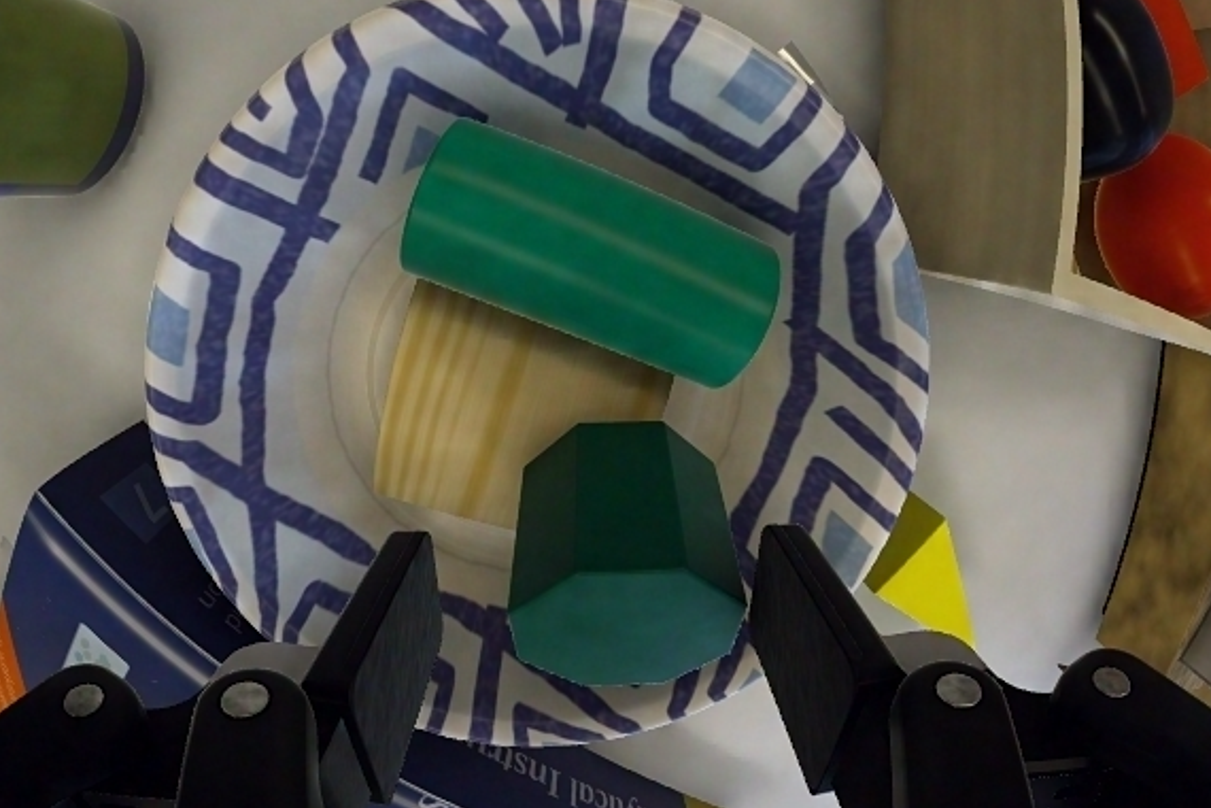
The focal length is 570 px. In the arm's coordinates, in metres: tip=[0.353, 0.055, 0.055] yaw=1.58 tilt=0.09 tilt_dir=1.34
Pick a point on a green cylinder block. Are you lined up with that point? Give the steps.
Green cylinder block: pixel (661, 264)
Going straight down, the gripper lands at: (580, 489)
Gap right in the image ≈ 0.010 m
Gap up in the image ≈ 0.049 m
Image right, in the arm's axes = (cos(yaw), sin(yaw)) = (cos(1.58), sin(1.58)) = (-0.009, 1.000)
Image up, in the arm's axes = (-sin(yaw), cos(yaw)) = (-1.000, -0.009)
Move = gap right × image right + gap up × image up = 0.010 × (-0.009, 1.000) + 0.049 × (-1.000, -0.009) = (-0.049, 0.010) m
Target = tip + move = (0.353, 0.055) + (-0.049, 0.010) = (0.304, 0.065) m
Length of the move = √((-0.049)² + 0.010²) = 0.050 m
Lined up (within 0.02 m)? 0.050 ≥ 0.02, so no
